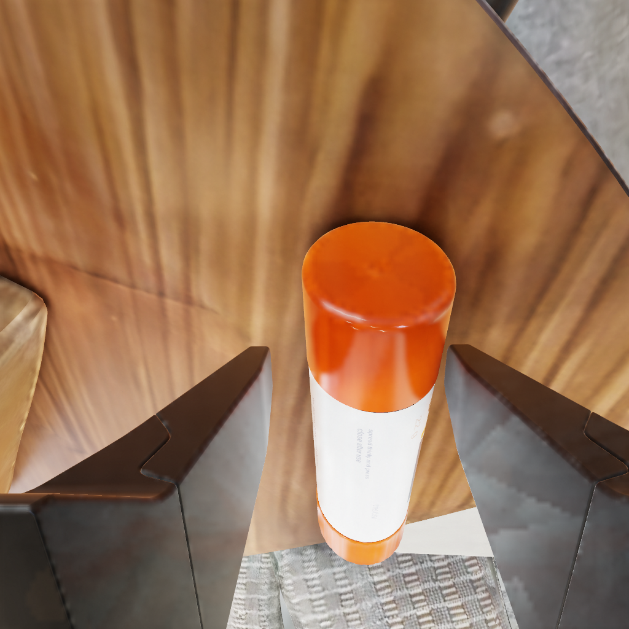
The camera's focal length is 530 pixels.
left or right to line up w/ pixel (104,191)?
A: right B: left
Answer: B: left
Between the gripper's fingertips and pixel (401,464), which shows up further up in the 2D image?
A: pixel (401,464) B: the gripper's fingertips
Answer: B: the gripper's fingertips
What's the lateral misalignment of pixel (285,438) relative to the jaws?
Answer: 1.9 centimeters left
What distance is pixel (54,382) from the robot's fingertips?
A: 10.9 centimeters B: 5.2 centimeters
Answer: A: 10.9 centimeters
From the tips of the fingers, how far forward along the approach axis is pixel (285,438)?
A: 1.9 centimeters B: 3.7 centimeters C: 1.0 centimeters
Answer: B: 3.7 centimeters
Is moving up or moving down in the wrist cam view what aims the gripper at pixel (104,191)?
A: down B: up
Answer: B: up
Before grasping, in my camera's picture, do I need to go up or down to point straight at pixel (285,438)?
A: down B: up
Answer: A: down
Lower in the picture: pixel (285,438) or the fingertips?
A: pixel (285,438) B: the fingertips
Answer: A: pixel (285,438)
